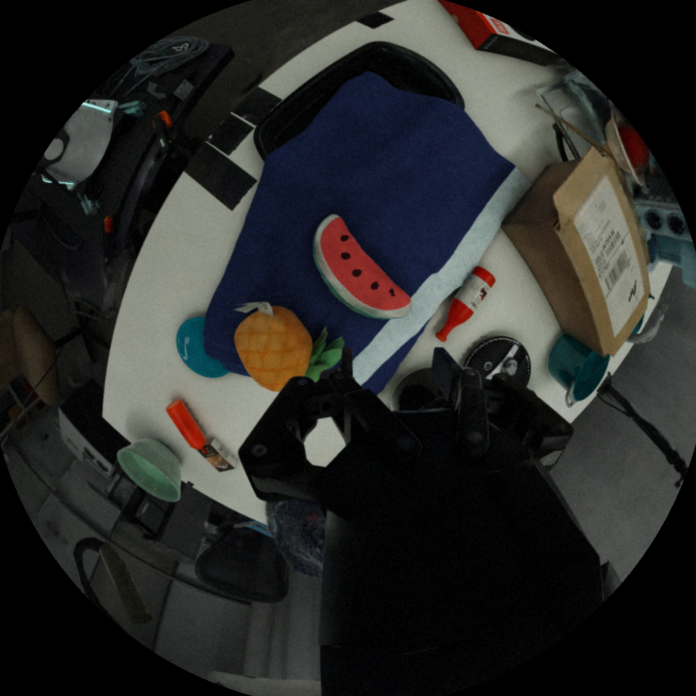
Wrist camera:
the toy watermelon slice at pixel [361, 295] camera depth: 25 centimeters
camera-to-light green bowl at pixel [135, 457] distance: 38 centimeters
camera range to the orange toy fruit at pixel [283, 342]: 24 centimeters
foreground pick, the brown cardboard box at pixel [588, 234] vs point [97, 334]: the brown cardboard box at pixel [588, 234]
